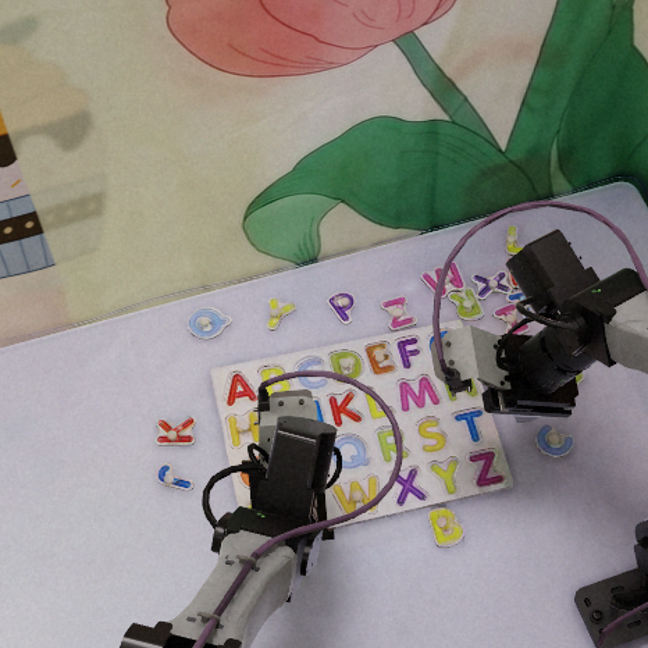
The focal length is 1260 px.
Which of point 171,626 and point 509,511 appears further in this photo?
point 509,511

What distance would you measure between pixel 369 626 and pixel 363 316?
1.262ft

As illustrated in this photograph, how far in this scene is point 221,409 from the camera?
143.9cm

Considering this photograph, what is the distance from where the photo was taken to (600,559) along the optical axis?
133.2 centimetres

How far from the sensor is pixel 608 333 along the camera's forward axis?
1094 mm

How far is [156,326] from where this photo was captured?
1.512 m

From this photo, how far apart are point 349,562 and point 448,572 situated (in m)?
0.105

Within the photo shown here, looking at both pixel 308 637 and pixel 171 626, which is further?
pixel 308 637

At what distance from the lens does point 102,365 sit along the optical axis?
148.4cm

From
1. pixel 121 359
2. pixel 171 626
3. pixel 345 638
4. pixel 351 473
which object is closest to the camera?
pixel 171 626

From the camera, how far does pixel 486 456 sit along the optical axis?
139.9 centimetres

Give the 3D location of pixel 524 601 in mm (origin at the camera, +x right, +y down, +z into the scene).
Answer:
(211, 291, 1310)

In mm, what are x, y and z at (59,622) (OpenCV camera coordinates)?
(-273, 308, 1315)

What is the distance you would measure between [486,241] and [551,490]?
346 millimetres

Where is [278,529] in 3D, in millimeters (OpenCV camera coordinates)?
(-38, 175, 1075)

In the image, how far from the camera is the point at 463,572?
4.362 ft

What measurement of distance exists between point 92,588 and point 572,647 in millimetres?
503

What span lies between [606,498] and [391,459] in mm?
241

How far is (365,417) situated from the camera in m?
1.428

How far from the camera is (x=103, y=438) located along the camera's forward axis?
1.431 meters

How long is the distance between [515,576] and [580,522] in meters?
0.098

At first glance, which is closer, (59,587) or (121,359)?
(59,587)

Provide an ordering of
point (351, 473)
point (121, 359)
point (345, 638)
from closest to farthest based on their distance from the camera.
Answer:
point (345, 638) → point (351, 473) → point (121, 359)
